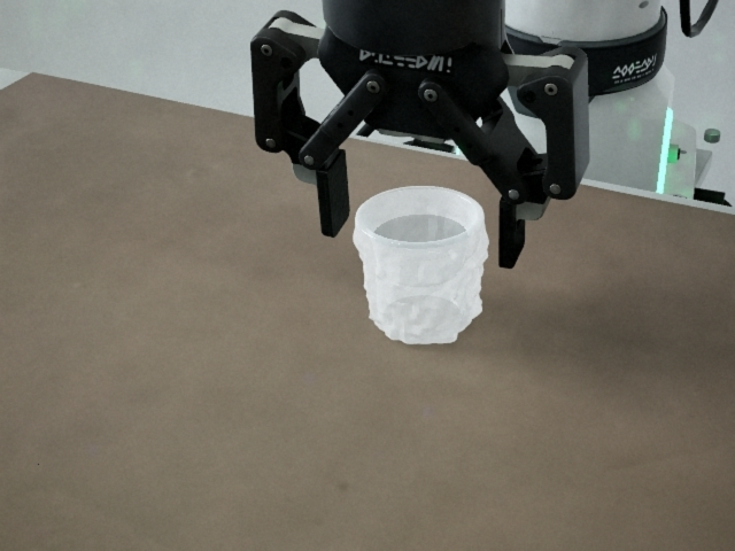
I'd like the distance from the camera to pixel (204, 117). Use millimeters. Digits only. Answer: 850
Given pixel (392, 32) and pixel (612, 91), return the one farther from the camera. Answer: pixel (612, 91)
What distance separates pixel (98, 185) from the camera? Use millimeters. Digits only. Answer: 768
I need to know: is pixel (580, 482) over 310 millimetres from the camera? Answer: Yes
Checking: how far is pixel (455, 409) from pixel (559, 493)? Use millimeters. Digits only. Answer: 68
